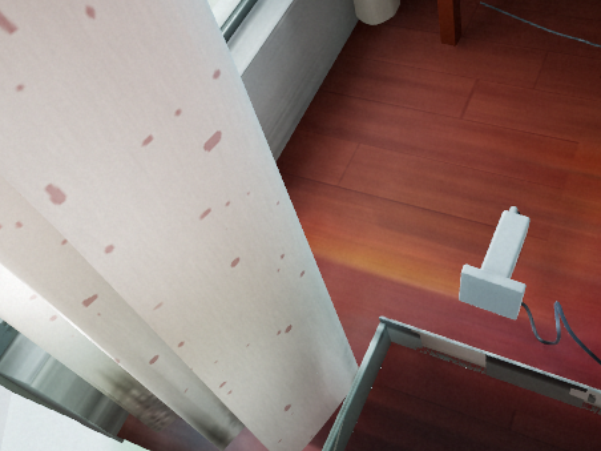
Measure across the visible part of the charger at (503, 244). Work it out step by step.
Actual size ≈ 16.2 cm
Edges: (485, 309), (514, 206)
Apparent size = √((514 − 485)² + (309 − 206)²) = 107 px
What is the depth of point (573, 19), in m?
1.597
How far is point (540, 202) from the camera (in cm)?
133.5
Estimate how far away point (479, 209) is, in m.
1.348
